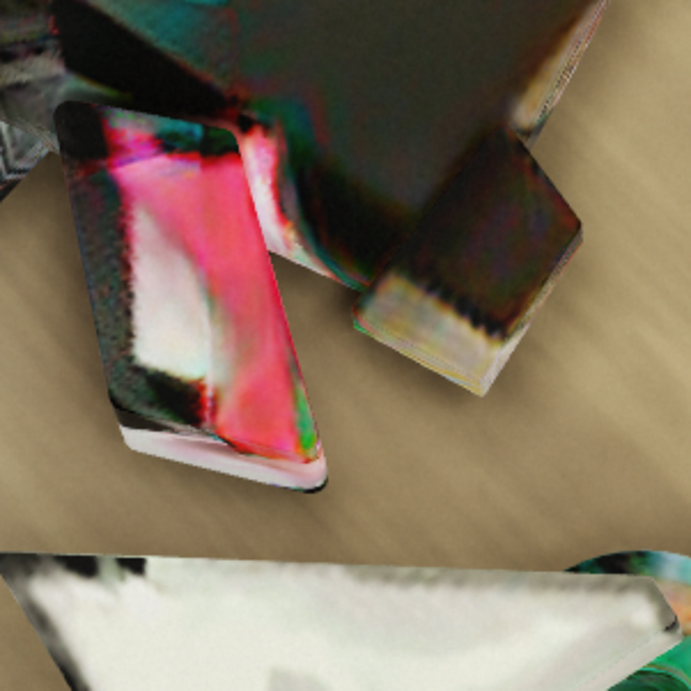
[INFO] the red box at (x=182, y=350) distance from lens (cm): 87.3
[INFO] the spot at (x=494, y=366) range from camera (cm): 88.3
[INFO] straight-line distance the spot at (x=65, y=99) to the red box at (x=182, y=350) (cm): 6.0
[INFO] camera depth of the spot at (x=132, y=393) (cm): 87.1
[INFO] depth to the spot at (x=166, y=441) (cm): 88.3
